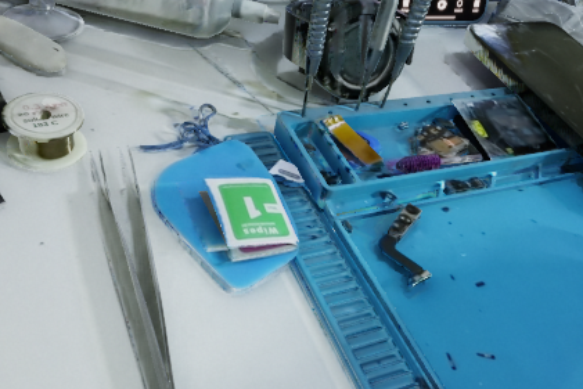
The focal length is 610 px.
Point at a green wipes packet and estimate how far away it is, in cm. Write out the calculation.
Position in the image: (243, 223)
Endpoints: (217, 226), (279, 198)
Apparent size = sqrt((279 - 217)**2 + (226 - 198)**2) = 68 px
Actual size ~ 2.9 cm
Depth = focal length * actual size / apparent size = 610 * 2.9 / 68 = 26.0 cm
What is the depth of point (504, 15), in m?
0.424
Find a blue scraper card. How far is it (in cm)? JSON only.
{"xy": [243, 161], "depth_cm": 28.3}
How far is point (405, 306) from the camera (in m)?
0.244
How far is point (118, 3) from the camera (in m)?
0.337
